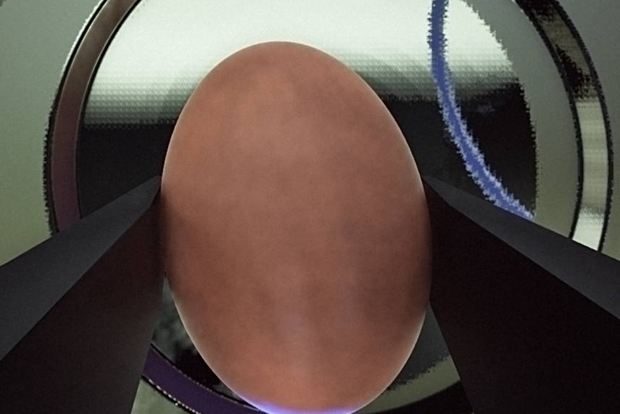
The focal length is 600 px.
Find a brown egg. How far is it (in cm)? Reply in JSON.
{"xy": [322, 329], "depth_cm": 7.8}
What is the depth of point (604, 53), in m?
0.146
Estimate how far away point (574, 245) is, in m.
0.072
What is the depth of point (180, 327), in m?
0.149
